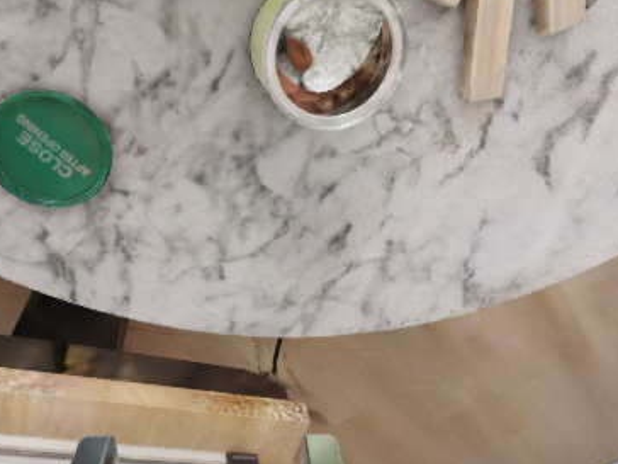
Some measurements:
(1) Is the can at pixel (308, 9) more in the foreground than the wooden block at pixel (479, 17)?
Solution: yep
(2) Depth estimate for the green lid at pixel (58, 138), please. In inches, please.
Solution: The green lid at pixel (58, 138) has a depth from the camera of 11.8 in.
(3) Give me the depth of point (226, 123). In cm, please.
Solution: Point (226, 123) sits 33.0 cm from the camera.
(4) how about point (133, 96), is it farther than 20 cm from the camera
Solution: yep
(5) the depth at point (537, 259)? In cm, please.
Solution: Point (537, 259) is at a depth of 47.0 cm.
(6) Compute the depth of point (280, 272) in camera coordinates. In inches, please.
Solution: Point (280, 272) is at a depth of 16.0 in.
